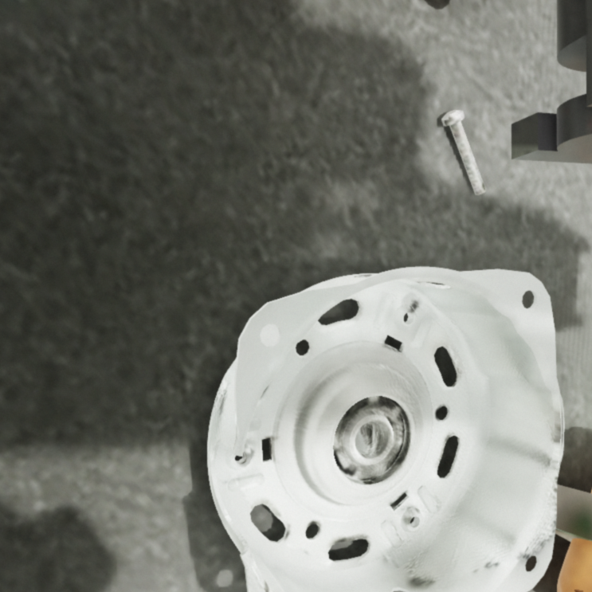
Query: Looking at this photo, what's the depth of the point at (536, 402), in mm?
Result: 175 mm.
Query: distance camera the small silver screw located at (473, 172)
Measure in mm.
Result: 188 mm.
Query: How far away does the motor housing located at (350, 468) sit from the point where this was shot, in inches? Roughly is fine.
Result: 7 in.
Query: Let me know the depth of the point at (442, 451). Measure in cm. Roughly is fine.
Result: 19 cm.
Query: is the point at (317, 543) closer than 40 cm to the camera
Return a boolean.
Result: True
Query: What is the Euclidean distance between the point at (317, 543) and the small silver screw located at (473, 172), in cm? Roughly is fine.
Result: 10 cm.
